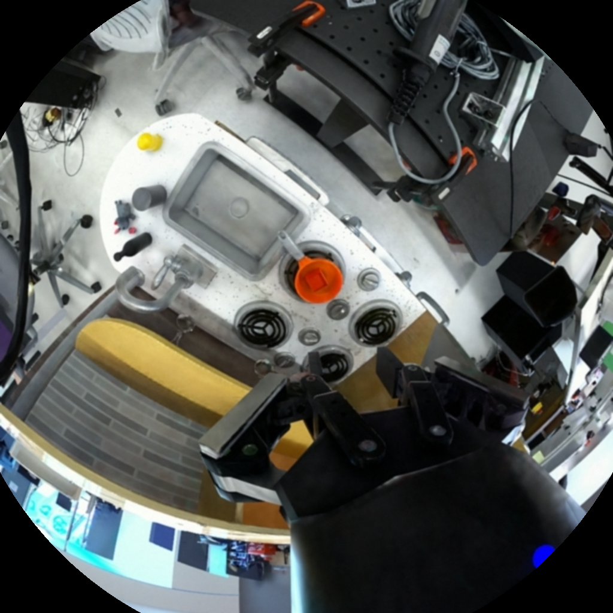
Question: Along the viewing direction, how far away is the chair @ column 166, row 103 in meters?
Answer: 0.589 m from the camera.

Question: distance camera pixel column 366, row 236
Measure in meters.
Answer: I'd say 0.575 m.

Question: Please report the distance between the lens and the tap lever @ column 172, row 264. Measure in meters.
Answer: It's roughly 0.392 m from the lens.

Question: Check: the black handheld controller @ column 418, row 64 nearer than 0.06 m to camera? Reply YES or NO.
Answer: NO.

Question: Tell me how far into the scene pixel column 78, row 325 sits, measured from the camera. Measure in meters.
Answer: Pixel column 78, row 325 sits about 0.263 m away.

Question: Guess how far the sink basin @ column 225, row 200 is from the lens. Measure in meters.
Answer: 0.451 m or so.

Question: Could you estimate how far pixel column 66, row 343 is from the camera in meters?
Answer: About 0.228 m.

